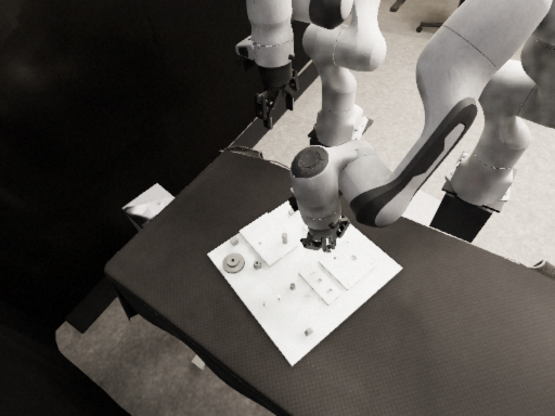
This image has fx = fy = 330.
which nearer the large grey gear at column 230, row 265 or point column 544, row 43	Point column 544, row 43.
the white board at column 270, row 299 or point column 233, row 411 in front	The white board at column 270, row 299.
Euclidean distance point column 400, row 306 to point column 455, row 193	17 inches.
point column 516, row 256 vs point column 400, row 306 closest	Point column 400, row 306.
